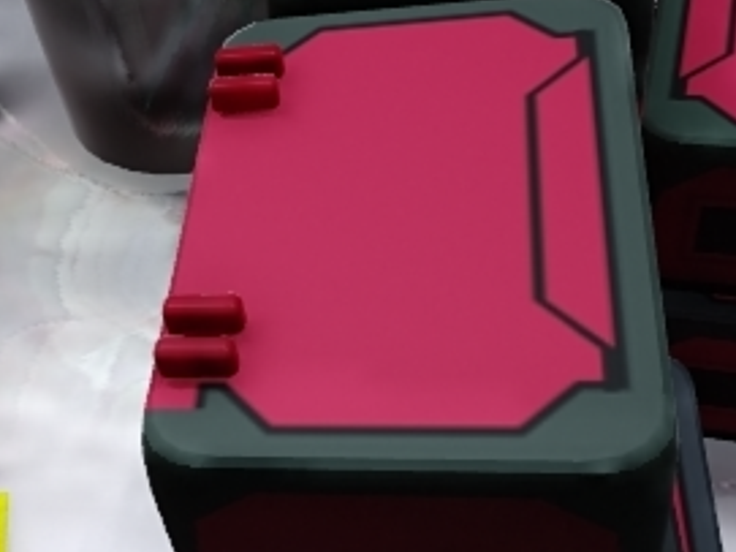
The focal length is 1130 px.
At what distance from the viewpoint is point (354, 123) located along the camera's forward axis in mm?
194

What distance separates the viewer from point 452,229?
176 mm

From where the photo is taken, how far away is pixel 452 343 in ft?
0.53

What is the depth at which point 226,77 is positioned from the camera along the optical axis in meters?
0.20

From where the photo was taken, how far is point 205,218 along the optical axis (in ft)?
0.60

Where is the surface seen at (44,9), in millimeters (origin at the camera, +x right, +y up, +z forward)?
(-100, 83, 348)

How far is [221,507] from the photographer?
6.19 inches

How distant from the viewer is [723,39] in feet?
0.88

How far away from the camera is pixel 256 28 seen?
0.21 m

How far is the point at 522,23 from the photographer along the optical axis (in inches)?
8.16
